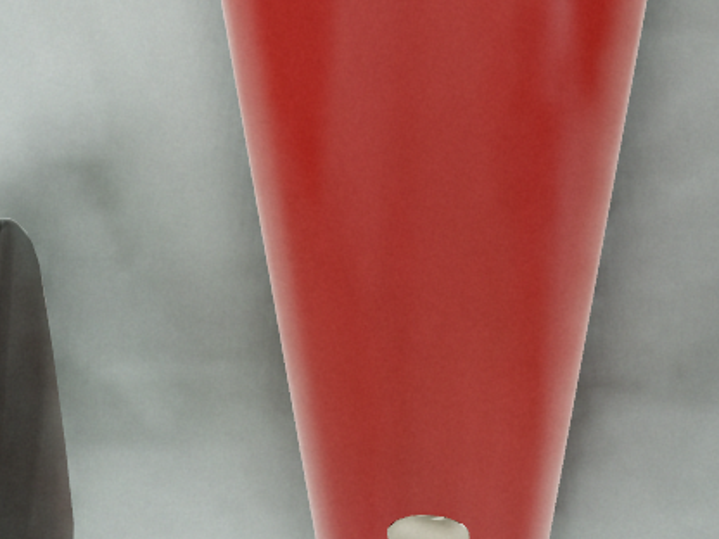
**Question:** Range to pixel (410, 187) (m)? Roughly is fine.
**Answer:** Around 0.06 m

**Question:** At what distance from the camera does pixel (66, 156) appear (m)? Roughly is fine.
**Answer:** Around 0.08 m

**Question:** What is the depth value of pixel (631, 322) (m)? Roughly is fine.
**Answer:** Around 0.09 m

**Question:** What's the z-distance of pixel (317, 258) from the camera (m)? Roughly is fine.
**Answer:** Around 0.07 m

**Question:** From the camera, how far is pixel (102, 246) (m)? Roughly is fine.
**Answer:** Around 0.09 m

